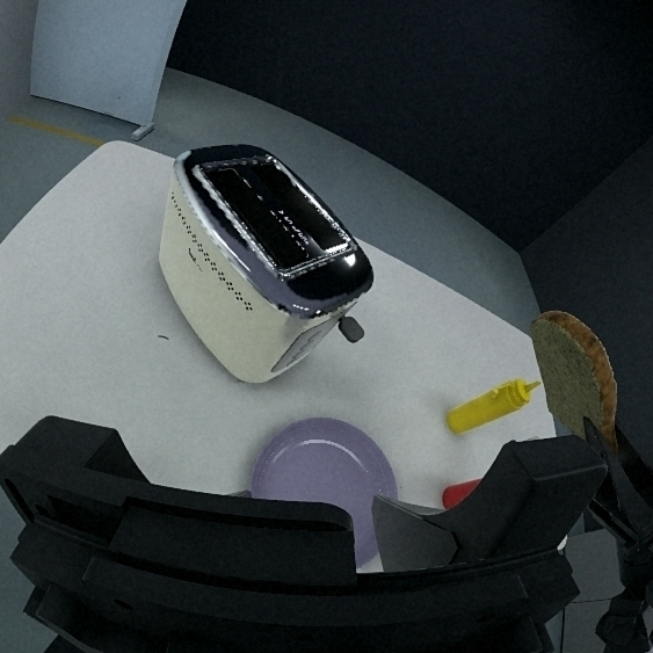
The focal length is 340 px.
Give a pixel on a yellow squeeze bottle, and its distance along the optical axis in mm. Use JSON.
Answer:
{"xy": [463, 416], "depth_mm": 502}

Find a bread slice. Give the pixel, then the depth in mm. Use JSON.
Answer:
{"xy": [557, 348], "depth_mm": 240}

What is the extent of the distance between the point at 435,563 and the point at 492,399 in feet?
1.484

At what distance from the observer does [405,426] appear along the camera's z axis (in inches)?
19.33

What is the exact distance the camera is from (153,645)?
0.025m

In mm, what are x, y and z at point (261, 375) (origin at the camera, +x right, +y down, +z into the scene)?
(-76, 56, 383)

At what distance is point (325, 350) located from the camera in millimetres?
496

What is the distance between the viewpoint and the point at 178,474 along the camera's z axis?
0.316 metres

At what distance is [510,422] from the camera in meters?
0.620

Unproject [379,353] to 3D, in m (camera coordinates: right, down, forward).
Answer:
(0.087, 0.044, 0.544)

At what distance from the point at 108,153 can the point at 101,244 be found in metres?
0.242

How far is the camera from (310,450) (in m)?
0.399

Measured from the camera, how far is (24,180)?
1.049m

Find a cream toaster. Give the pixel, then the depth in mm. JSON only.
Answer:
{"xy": [238, 277], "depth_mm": 286}

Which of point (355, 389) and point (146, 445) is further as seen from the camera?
point (355, 389)

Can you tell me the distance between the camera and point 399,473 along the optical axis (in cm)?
44.2

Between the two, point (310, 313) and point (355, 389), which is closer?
point (310, 313)

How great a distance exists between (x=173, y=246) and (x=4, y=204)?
4.884ft

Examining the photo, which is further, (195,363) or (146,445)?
(195,363)

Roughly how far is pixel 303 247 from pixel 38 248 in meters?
0.392
